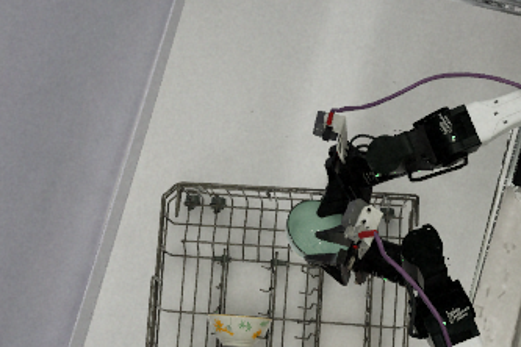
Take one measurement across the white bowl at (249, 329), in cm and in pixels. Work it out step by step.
Physical span ≈ 9.4 cm
Edges: (212, 329), (264, 332)
Span in pixels = √((264 − 212)² + (332 − 329)²) = 52 px
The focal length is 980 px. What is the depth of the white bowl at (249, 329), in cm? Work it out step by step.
Distance from the camera = focal length × physical span / span in pixels = 980 × 9.4 / 52 = 177.2 cm
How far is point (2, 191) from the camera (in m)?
1.35
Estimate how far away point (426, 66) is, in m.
1.96
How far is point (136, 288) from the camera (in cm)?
193.1
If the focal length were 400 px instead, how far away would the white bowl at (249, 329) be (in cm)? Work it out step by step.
Distance from the camera = focal length × physical span / span in pixels = 400 × 9.4 / 52 = 72.3 cm
